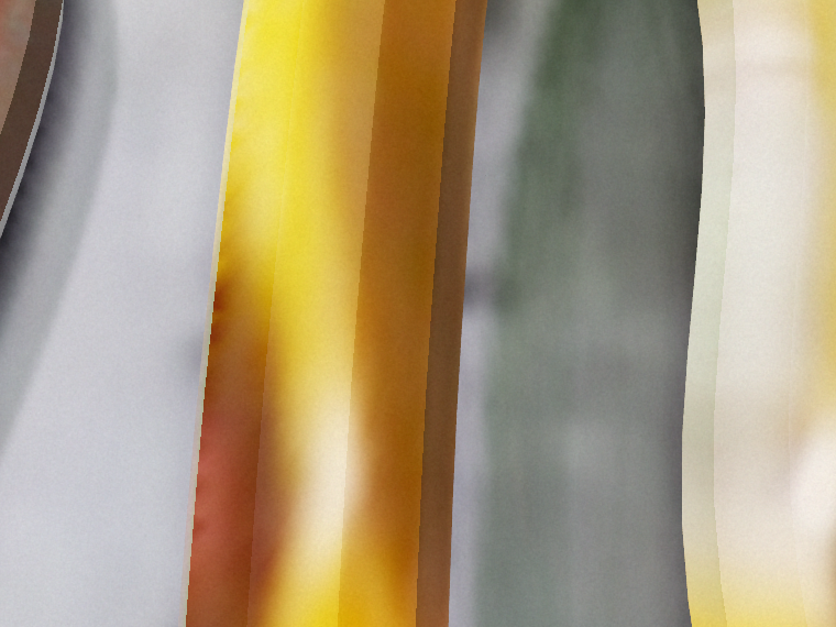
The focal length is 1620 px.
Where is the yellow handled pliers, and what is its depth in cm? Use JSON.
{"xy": [363, 370], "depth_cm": 9.9}
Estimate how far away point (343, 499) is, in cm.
9.6
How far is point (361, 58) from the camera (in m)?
0.104
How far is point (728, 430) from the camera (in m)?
0.100
